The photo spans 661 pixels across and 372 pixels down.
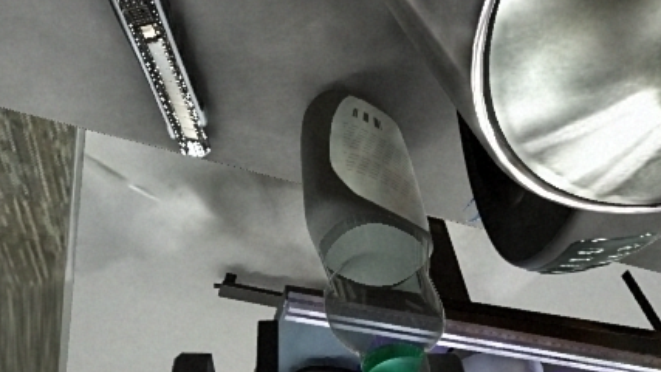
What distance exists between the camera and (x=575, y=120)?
135 mm

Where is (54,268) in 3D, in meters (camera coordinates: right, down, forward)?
(-0.908, 0.272, 1.699)

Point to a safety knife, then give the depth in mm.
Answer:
(149, 30), 340 mm

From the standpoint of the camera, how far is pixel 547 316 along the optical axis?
31.07 inches

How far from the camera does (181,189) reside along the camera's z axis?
153.6cm

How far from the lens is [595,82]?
0.128m

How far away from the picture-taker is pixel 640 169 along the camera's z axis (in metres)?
0.146

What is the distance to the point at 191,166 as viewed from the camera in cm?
148.7

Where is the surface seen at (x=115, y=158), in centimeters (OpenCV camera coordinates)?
(-59.6, -7.1, 145.1)

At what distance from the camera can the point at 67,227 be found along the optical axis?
1591mm

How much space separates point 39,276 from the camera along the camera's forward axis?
171.7cm

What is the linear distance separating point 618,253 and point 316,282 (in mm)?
1671

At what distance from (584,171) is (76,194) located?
1.583 m

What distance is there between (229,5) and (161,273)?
1537mm

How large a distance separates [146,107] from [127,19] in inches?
3.00
